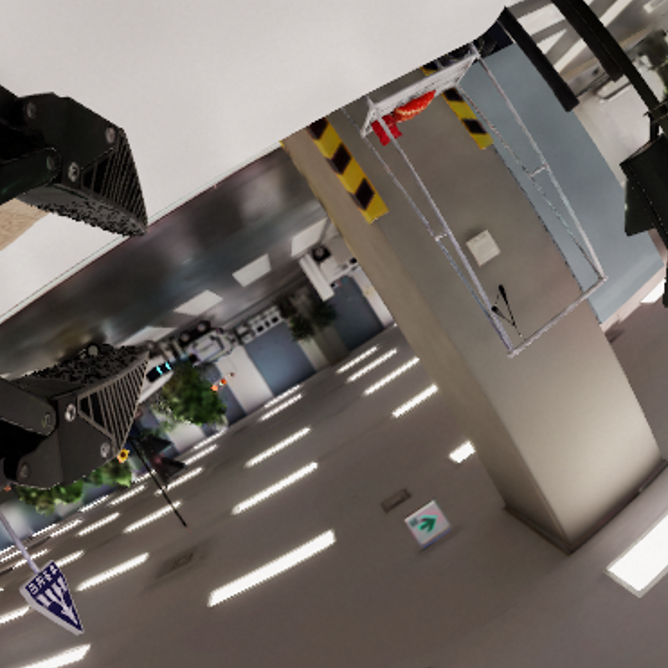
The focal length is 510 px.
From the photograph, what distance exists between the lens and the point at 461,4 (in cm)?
47.8

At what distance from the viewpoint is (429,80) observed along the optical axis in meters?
1.788

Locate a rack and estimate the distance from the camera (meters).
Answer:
(380,110), 1.859 meters

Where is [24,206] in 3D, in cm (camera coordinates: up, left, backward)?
(7.7, 19.9, -28.1)

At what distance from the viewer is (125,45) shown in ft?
0.868

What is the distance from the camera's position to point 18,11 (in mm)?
184

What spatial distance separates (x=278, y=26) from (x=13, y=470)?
365 millimetres

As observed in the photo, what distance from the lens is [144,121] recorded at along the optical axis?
0.367m

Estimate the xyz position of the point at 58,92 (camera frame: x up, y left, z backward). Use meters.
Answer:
(0.149, 0.175, -0.266)

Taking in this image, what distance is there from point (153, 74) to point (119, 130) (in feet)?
0.705

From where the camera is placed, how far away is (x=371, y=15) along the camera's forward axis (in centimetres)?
40.4

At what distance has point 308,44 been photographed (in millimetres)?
397

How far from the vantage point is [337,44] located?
0.426 m
